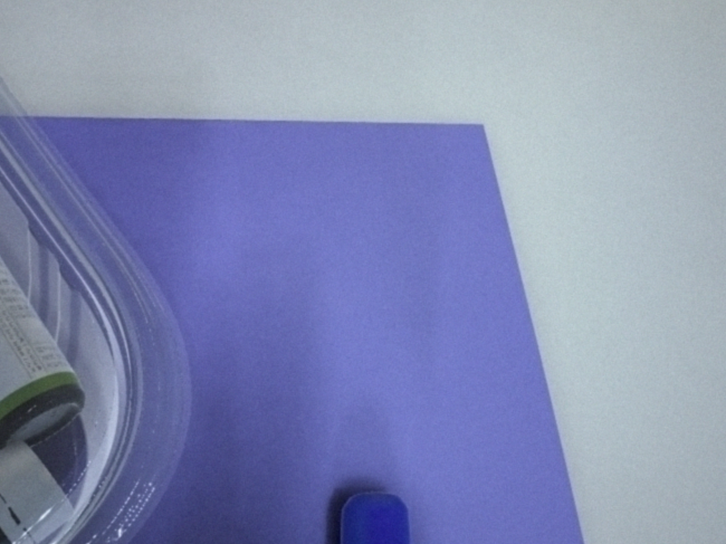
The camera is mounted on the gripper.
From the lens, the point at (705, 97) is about 12.5 inches away.
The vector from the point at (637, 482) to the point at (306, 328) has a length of 4.1 inches.
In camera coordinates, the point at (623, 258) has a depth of 10.9 inches.
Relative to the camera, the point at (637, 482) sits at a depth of 9.6 inches.
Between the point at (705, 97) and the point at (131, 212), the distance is 8.3 inches.
